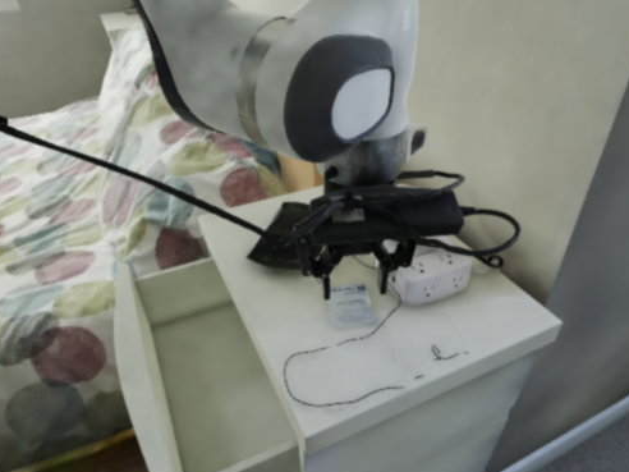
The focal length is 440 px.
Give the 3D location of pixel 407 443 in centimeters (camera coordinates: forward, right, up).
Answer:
(56.3, 12.3, -27.5)

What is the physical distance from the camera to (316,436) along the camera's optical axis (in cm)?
43.5

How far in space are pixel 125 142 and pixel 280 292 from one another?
88.6 centimetres

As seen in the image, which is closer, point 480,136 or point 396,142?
point 396,142

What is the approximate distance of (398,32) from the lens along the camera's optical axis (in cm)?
34.8

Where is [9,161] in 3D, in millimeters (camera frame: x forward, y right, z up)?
(1621, -1096, 262)

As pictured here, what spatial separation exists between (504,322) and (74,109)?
6.577 ft

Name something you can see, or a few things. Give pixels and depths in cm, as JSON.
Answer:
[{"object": "small wipe sachet", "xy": [354, 311], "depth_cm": 56.5}]

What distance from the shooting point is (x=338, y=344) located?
0.525m

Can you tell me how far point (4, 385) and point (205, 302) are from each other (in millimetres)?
441

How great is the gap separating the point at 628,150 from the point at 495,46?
212mm

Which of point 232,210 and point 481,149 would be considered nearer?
point 481,149

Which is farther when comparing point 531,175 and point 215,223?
point 215,223

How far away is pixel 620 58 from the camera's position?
0.448 meters

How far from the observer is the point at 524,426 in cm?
86.0

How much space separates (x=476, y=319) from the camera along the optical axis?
1.819 ft

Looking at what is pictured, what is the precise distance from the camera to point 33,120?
1.931 meters

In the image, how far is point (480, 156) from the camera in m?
0.671
